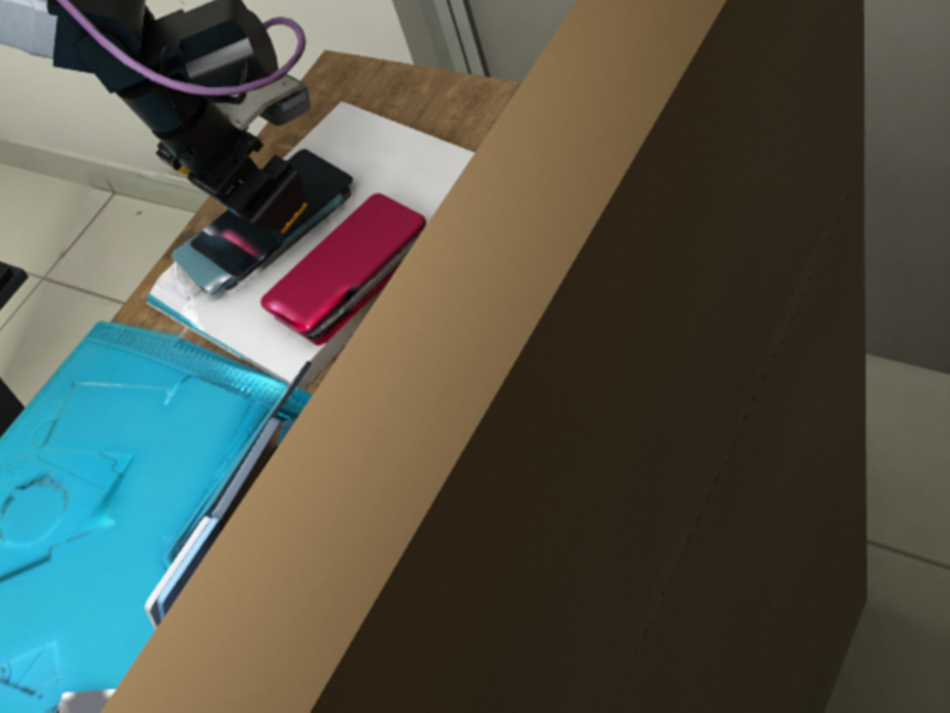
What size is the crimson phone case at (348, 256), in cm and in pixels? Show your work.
Physical size ≈ 15.4 cm
Edges: (282, 320), (403, 205)
Apparent size = √((403 − 282)² + (320 − 205)²) = 167 px
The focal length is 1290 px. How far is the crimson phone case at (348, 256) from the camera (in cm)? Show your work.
Depth = focal length × physical size / apparent size = 1290 × 15.4 / 167 = 119.0 cm
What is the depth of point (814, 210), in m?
1.043
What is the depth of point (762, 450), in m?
1.084
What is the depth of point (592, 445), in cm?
74.7
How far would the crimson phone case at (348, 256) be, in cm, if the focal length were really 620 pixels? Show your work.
Depth = focal length × physical size / apparent size = 620 × 15.4 / 167 = 57.2 cm
